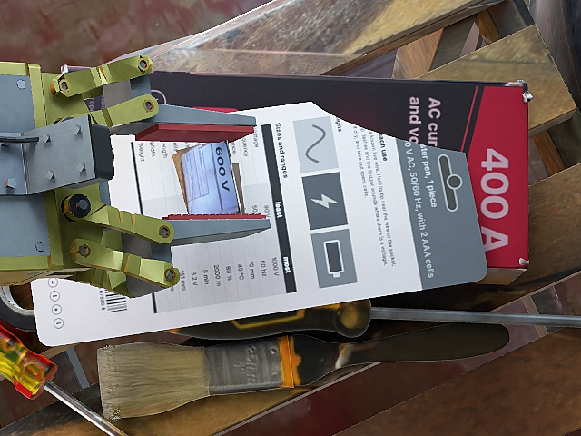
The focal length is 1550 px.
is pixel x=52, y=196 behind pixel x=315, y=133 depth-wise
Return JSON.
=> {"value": false}
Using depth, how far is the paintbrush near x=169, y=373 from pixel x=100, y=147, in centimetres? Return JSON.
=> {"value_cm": 23.1}
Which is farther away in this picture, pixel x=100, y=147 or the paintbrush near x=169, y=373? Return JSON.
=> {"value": "paintbrush near x=169, y=373"}
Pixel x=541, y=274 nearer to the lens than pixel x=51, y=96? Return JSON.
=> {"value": false}
